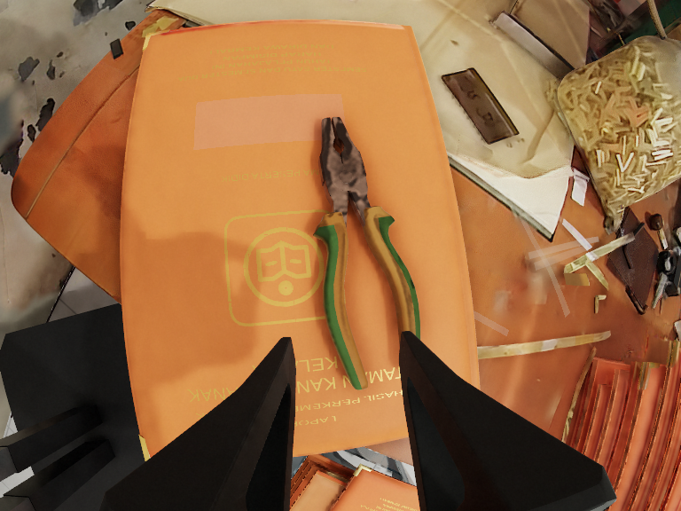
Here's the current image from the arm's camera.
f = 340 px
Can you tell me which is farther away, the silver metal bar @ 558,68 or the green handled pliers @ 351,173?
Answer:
The silver metal bar, by depth.
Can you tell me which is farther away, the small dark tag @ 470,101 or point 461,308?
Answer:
The small dark tag @ 470,101, by depth.
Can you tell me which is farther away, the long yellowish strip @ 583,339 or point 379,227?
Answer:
The long yellowish strip @ 583,339, by depth.
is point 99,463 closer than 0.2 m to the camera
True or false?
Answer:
False.
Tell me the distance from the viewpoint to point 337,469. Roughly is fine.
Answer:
I'd say 0.52 m.
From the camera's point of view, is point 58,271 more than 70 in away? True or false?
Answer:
False.
